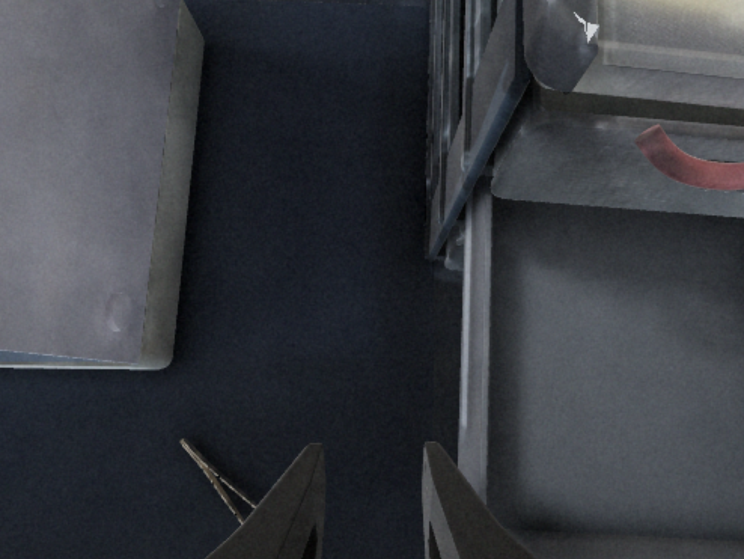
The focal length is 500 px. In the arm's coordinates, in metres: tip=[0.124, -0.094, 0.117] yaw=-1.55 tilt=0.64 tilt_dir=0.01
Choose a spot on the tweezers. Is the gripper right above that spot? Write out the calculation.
Tweezers: at (208, 470)
Spot straight below the gripper: (377, 424)
Error right in the picture ≈ -0.072 m
Error up in the picture ≈ -0.017 m
Picture right, in the arm's axes = (cos(yaw), sin(yaw)) = (cos(-1.55), sin(-1.55)) = (0.021, -1.000)
Picture up, in the arm's axes = (-sin(yaw), cos(yaw)) = (1.000, 0.021)
Move = error right * picture right + error up * picture up = -0.072 * (0.021, -1.000) + (-0.017) * (1.000, 0.021) = (-0.019, 0.072) m
Target = tip + move = (0.124, -0.094) + (-0.019, 0.072) = (0.105, -0.022) m
Length of the move = sqrt((-0.019)^2 + 0.072^2) = 0.074 m
Lined up (within 0.02 m)? 0.074 >= 0.02, so no
